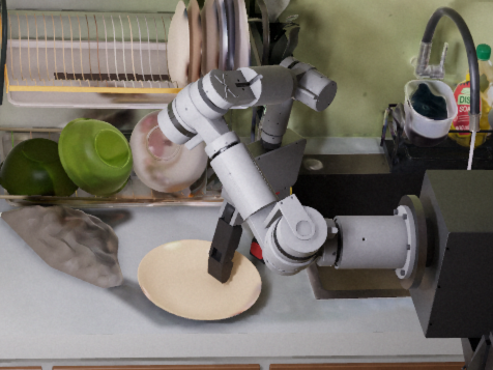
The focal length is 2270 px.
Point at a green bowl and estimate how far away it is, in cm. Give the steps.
Location: (99, 143)
Opposite edges: (58, 144), (132, 169)
Span in pixels = √((132 − 58)² + (169 − 144)²) = 78 px
True span ≈ 15.8 cm
Depth = focal length × true span ÷ span in pixels = 2270 × 15.8 ÷ 78 = 459.8 cm
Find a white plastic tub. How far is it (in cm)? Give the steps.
Location: (431, 134)
Opposite edges: (430, 79), (430, 147)
Span in pixels = 147 − 79 = 68 px
True span ≈ 15.2 cm
Depth = focal length × true span ÷ span in pixels = 2270 × 15.2 ÷ 68 = 507.4 cm
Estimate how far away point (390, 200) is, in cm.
492.1
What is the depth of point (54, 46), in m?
4.58
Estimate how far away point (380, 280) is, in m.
4.92
